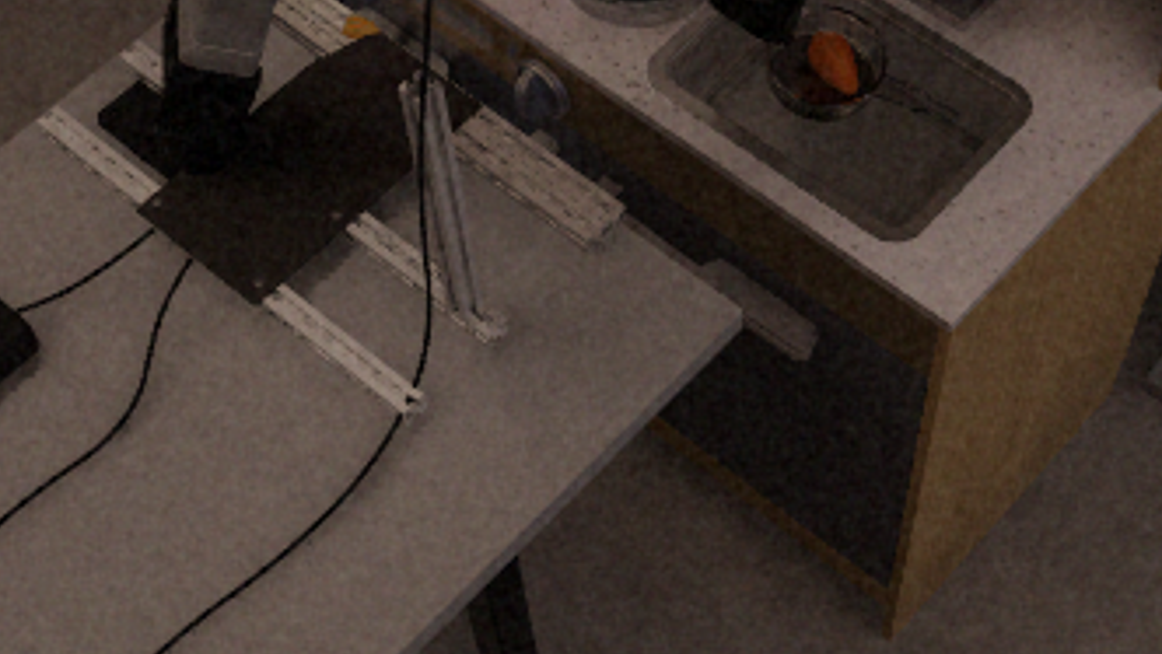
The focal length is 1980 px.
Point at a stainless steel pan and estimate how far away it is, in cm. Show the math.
Pixel: (817, 96)
Endpoints: (821, 122), (887, 55)
Size in the image = √((887 − 821)² + (122 − 55)²) = 94 px
Real size ≈ 7.4 cm
Depth = focal length × real size / size in the image = 1980 × 7.4 / 94 = 155.9 cm
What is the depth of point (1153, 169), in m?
1.66
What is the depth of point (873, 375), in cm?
160.4
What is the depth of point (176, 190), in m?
1.49
